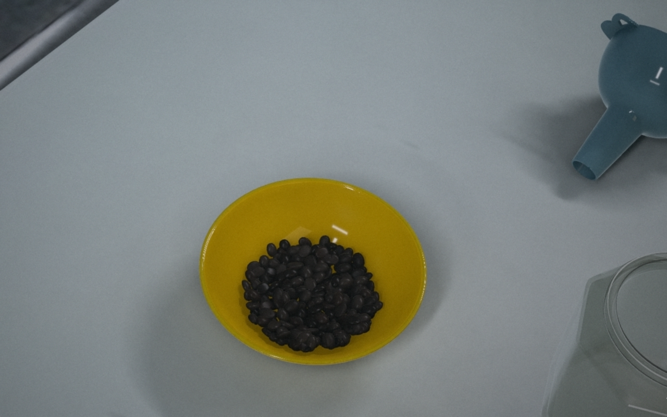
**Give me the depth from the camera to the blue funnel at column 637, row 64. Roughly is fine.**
31 inches.

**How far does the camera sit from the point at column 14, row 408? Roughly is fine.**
26 inches.

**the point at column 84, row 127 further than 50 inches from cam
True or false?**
False.

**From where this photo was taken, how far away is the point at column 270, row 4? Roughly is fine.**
37 inches.

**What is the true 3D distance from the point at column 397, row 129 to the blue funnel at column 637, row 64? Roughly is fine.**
8 inches.

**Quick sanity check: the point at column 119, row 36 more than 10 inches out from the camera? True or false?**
True.

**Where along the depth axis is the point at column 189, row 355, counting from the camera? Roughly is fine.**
28 inches.

